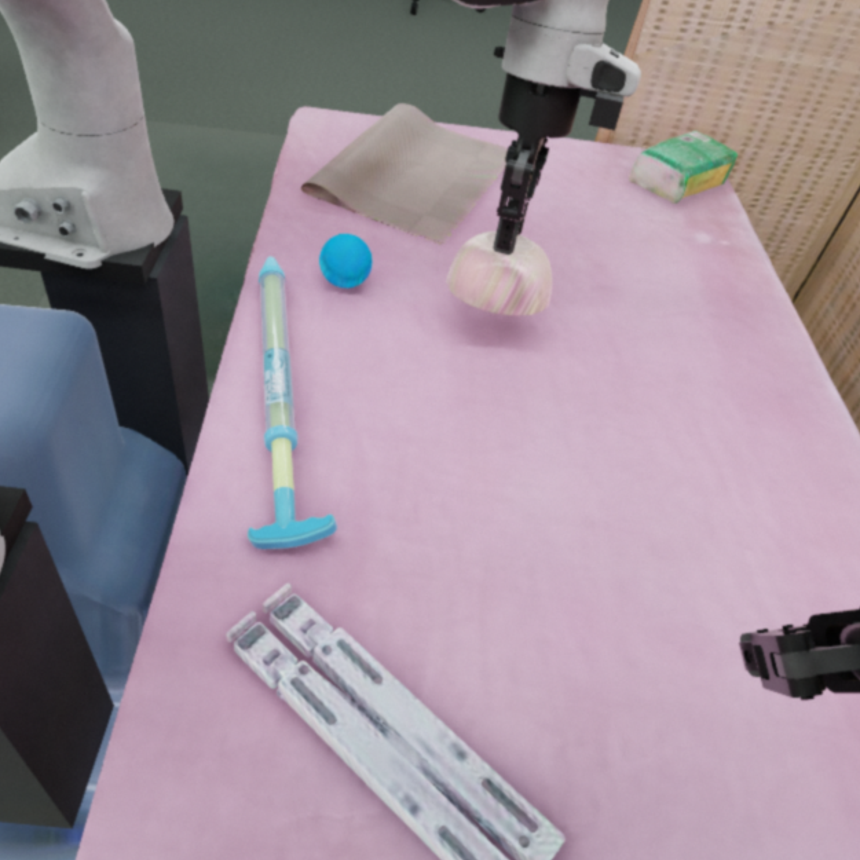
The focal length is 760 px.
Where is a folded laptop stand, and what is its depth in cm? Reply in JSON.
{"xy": [410, 764], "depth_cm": 53.3}
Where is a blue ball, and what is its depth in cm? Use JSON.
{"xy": [337, 266], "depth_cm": 88.5}
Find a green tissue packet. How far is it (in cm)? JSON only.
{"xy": [663, 176], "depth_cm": 115.2}
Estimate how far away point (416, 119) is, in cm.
122.2
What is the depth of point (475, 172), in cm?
115.4
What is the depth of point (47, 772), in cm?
74.6
